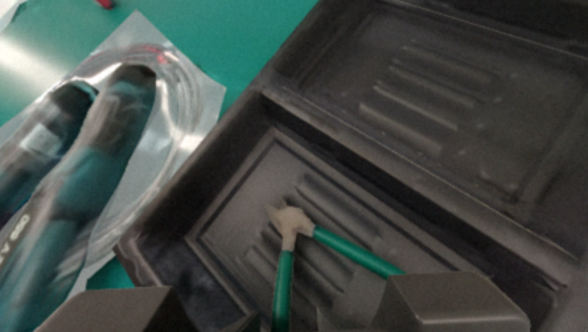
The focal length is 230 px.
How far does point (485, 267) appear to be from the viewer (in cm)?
14.3

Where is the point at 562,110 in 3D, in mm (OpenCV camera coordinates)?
(190, -39, 166)

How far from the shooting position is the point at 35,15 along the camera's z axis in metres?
0.43

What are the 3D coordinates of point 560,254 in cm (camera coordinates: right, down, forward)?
(13.2, 4.4, 11.7)

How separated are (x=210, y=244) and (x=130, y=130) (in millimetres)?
144

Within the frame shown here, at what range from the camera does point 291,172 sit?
20.2 centimetres

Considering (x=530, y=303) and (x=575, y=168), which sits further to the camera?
(x=575, y=168)

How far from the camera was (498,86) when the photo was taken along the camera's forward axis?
18.2cm

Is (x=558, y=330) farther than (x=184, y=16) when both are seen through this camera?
No

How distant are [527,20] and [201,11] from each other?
0.34 meters

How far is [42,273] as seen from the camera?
0.576 feet

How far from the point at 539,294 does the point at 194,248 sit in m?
0.22

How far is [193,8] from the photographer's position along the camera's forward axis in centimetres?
31.9

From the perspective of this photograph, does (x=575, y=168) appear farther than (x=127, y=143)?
No

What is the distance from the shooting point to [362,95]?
0.684ft

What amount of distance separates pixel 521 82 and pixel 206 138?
0.813ft

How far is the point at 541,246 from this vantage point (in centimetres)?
11.9
